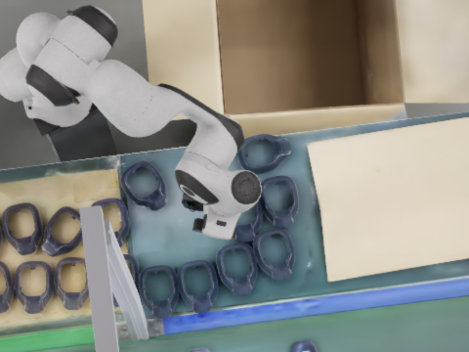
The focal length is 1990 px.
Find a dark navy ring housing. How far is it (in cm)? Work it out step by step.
Location: (41, 300)
Edge pixels: (34, 261), (34, 313)
Size in pixels = 313 - 261 = 52 px
True size ~ 11.9 cm
Distance = focal length * true size / size in pixels = 1990 * 11.9 / 52 = 455.4 cm
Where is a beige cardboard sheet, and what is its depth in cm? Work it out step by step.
Location: (384, 223)
Edge pixels: (387, 130), (409, 268)
Size in pixels = sqrt((409 - 387)**2 + (268 - 130)**2) = 140 px
True size ~ 32.5 cm
Distance = focal length * true size / size in pixels = 1990 * 32.5 / 140 = 462.0 cm
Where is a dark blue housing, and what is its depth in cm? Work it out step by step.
Location: (249, 231)
Edge pixels: (237, 240), (261, 213)
Size in pixels = sqrt((261 - 237)**2 + (240 - 213)**2) = 36 px
True size ~ 8.4 cm
Distance = focal length * true size / size in pixels = 1990 * 8.4 / 36 = 464.3 cm
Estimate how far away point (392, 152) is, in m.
4.55
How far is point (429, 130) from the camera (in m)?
4.56
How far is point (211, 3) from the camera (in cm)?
462.2
